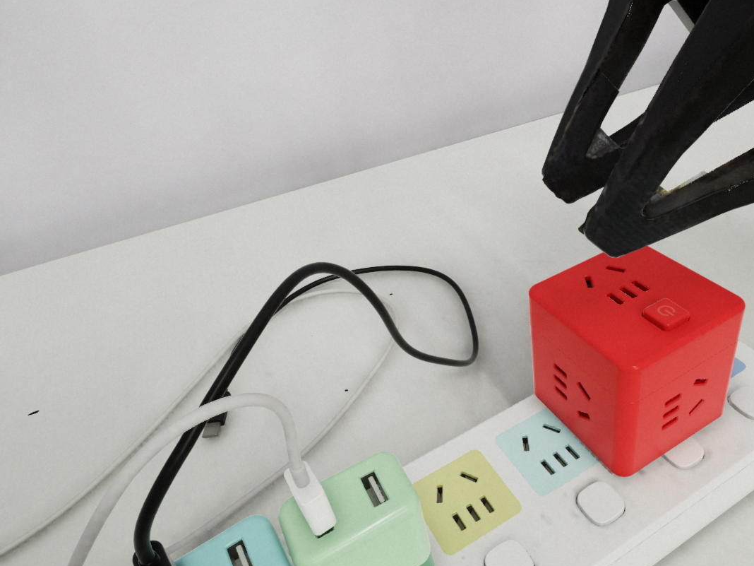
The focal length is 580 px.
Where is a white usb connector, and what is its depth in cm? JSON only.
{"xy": [309, 498], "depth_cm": 16.1}
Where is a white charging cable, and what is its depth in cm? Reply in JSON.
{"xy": [90, 540], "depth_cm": 12.7}
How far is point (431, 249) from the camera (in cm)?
42.1
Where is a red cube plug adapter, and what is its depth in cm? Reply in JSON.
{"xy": [627, 344], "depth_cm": 20.1}
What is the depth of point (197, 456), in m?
0.293
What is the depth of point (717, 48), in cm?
12.4
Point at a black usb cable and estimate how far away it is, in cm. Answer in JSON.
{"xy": [235, 363], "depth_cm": 14.6}
